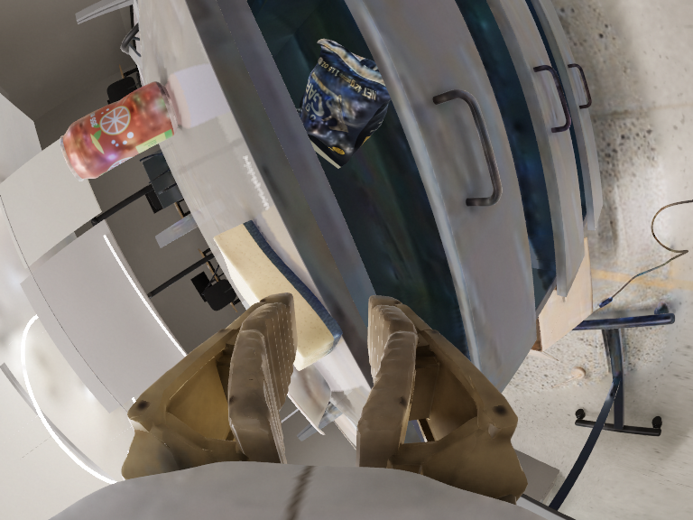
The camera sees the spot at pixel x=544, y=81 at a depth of 12.4 in.
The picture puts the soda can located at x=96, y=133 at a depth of 7.6 in.
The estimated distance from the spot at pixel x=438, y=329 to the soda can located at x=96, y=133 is 18.9 in.
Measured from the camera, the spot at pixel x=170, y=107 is 9.1 in away.
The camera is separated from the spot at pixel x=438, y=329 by 16.3 in.
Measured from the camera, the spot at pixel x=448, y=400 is 3.0 in away.
